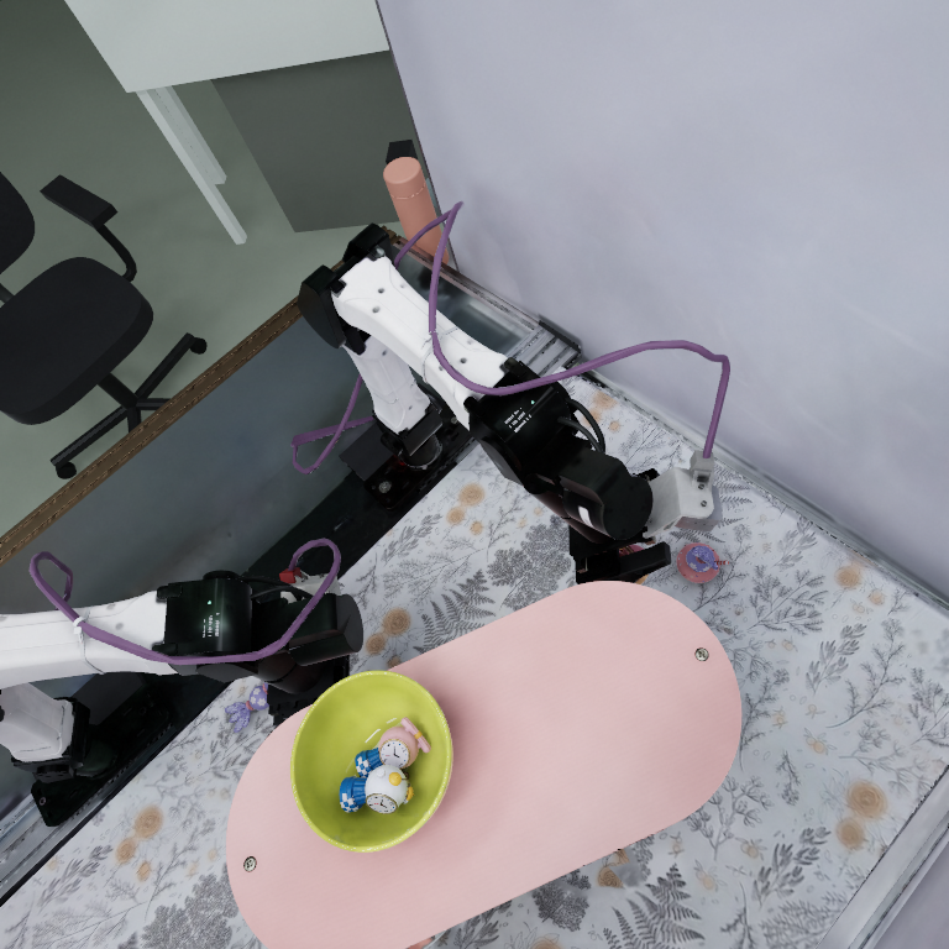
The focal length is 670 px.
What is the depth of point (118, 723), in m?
0.940
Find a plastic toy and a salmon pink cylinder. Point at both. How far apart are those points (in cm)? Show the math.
Plastic toy: pixel (692, 564), depth ~ 85.3 cm
Salmon pink cylinder: pixel (405, 187), depth ~ 120.8 cm
Difference across the image ~ 74.3 cm
Depth difference = 120.8 - 85.3 = 35.5 cm
Straight-line distance = sqrt(difference across the image**2 + depth difference**2) = sqrt(74.3**2 + 35.5**2) = 82.3 cm
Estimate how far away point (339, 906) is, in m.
0.471
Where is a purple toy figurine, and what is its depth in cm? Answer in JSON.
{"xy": [260, 703], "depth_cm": 90.6}
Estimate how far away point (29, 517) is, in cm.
118.4
